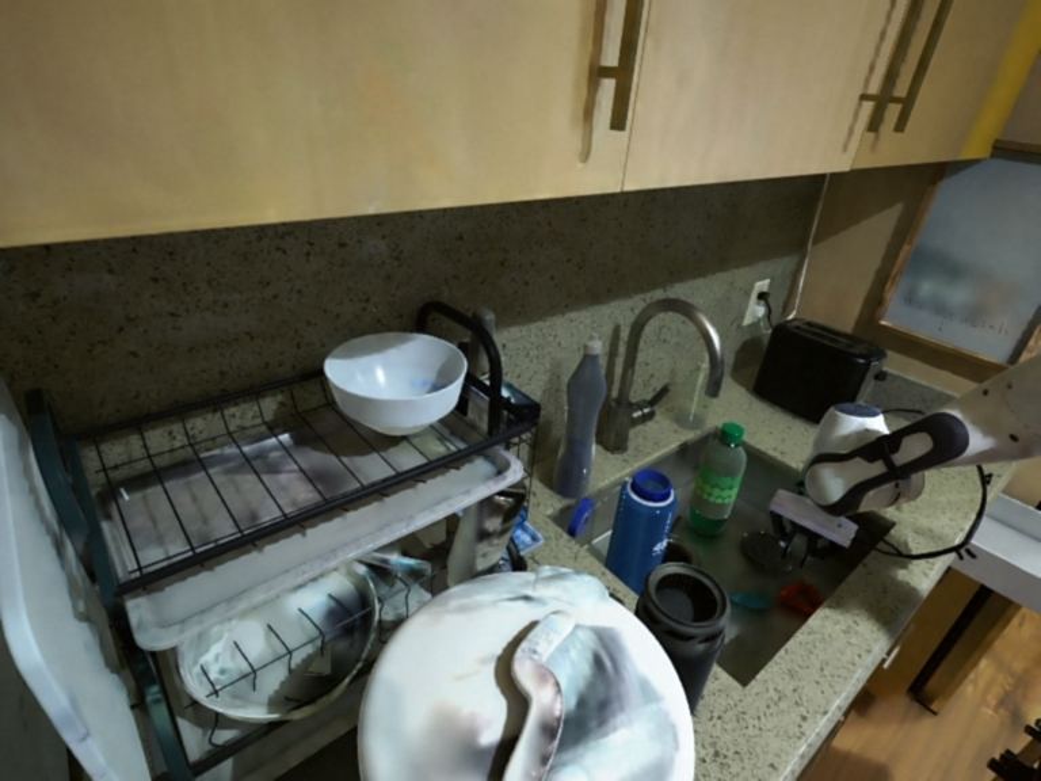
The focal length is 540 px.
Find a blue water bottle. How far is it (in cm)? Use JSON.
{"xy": [652, 524], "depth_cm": 85.6}
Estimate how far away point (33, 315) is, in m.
0.494
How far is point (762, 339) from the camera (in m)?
1.530
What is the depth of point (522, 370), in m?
0.947
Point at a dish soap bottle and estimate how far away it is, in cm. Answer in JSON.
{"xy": [583, 423], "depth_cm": 92.5}
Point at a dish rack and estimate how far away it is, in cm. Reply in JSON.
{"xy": [241, 509], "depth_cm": 56.2}
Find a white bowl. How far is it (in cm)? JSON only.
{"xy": [397, 369], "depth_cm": 69.9}
